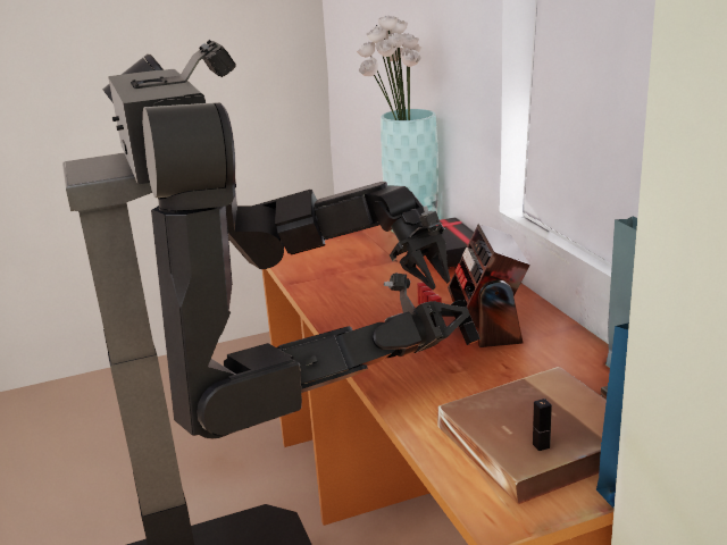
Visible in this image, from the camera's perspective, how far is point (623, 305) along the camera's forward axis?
4.730 ft

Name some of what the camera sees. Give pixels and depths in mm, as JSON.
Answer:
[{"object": "flat brown box", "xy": [536, 488], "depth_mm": 1190}, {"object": "dark wooden rack", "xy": [485, 299], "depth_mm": 1573}, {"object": "teal vase", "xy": [419, 160], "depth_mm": 2113}]

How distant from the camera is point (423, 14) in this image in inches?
84.87

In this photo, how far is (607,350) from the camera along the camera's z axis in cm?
157.8

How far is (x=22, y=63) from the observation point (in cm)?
265.5

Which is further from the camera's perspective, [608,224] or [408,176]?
[408,176]

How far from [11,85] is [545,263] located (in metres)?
1.90

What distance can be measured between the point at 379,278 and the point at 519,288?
334 mm

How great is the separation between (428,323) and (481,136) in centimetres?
74.9

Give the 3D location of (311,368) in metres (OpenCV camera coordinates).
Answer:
(-0.081, 0.151, 1.271)

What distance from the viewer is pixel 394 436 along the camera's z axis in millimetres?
1367

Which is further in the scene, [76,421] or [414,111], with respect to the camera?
[76,421]

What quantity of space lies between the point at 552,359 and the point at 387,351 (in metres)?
0.39

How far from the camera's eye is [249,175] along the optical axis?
3.07 metres

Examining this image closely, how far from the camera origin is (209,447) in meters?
2.62

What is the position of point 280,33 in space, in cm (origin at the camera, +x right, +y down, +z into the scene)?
(-30.1, -86.3, 291.9)

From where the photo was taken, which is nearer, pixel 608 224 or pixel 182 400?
pixel 182 400

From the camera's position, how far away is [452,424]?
4.340ft
